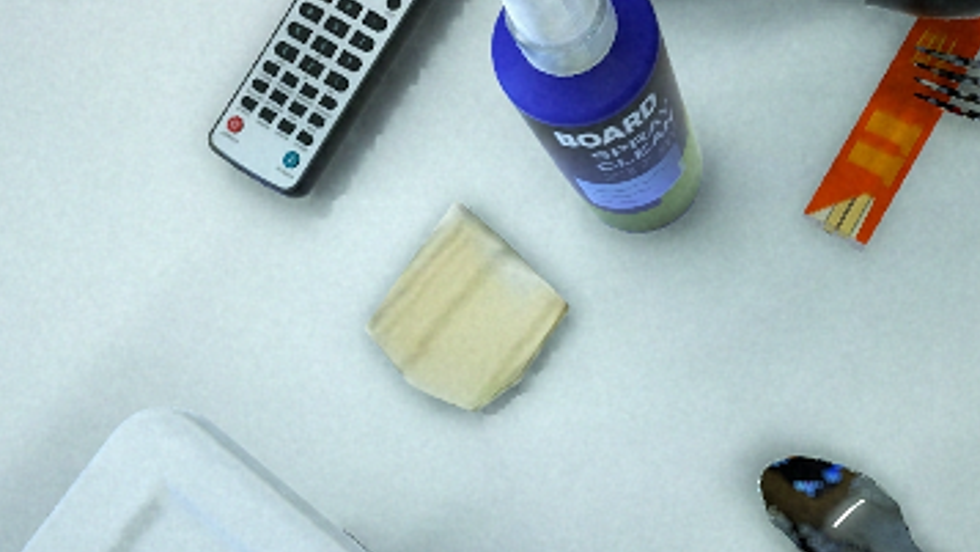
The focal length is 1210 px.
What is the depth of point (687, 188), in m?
0.457
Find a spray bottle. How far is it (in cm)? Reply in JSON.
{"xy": [616, 174], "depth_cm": 40.1}
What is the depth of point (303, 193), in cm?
50.1
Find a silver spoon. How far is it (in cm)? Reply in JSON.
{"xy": [855, 545], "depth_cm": 44.6}
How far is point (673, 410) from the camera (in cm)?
46.9
